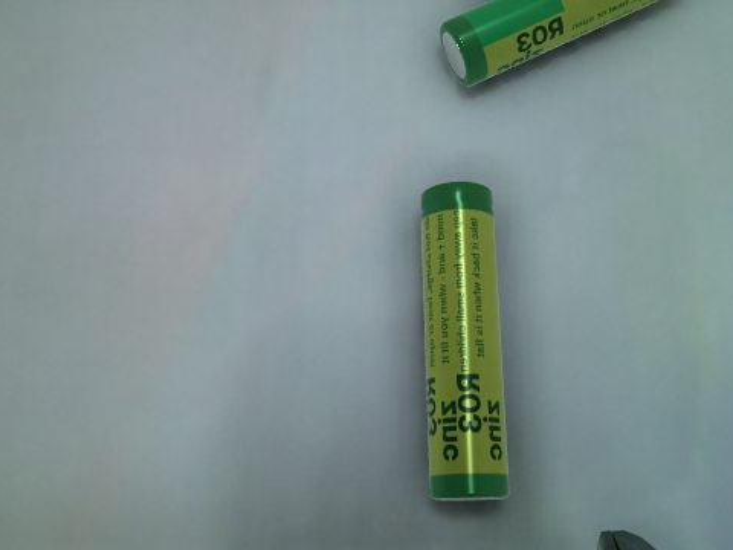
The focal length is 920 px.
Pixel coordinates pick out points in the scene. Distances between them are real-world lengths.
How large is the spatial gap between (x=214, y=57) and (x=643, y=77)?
0.07 m

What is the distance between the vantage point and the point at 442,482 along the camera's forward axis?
0.12m

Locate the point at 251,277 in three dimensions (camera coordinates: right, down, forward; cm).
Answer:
(-1.7, 0.0, 13.4)

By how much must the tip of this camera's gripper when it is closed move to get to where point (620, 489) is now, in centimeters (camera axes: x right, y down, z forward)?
(3.3, -0.5, 2.8)

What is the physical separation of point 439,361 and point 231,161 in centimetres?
4.5

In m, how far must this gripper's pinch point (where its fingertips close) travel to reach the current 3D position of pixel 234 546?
0.03

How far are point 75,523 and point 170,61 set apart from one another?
7.0cm

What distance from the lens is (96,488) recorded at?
0.415 ft

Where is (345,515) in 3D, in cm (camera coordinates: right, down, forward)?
(-0.3, 3.3, 12.5)

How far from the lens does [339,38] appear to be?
0.14 metres

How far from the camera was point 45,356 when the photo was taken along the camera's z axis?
0.432 feet

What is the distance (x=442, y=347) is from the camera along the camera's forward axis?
4.80 inches

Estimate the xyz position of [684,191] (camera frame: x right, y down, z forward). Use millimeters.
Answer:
(47, -12, 137)

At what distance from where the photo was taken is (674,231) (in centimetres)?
13.5

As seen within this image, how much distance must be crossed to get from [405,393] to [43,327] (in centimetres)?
5.3

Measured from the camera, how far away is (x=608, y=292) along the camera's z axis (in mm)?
133

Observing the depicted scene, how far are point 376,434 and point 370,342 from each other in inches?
0.51

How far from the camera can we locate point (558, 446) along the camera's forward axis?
12.7 centimetres

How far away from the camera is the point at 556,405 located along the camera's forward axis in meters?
0.13

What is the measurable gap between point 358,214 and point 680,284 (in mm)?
48

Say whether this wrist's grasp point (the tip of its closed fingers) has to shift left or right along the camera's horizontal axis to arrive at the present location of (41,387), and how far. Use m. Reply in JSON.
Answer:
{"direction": "left", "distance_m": 0.047}
